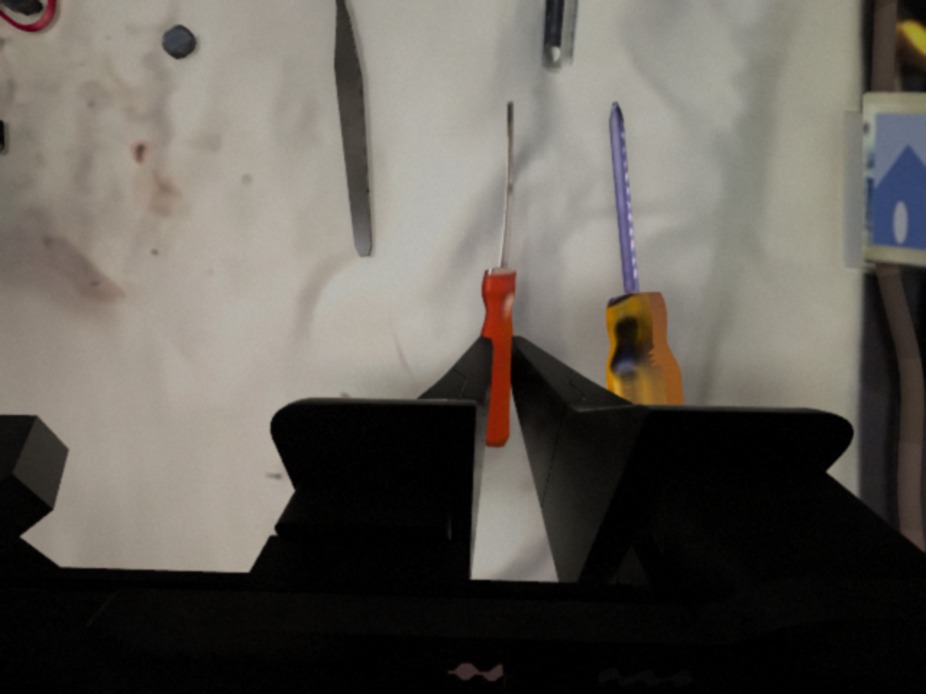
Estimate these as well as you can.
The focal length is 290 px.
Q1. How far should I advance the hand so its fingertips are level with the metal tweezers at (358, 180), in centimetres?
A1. Around 3.9 centimetres.

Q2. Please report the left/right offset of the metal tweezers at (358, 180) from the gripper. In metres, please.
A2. Left 0.057 metres.

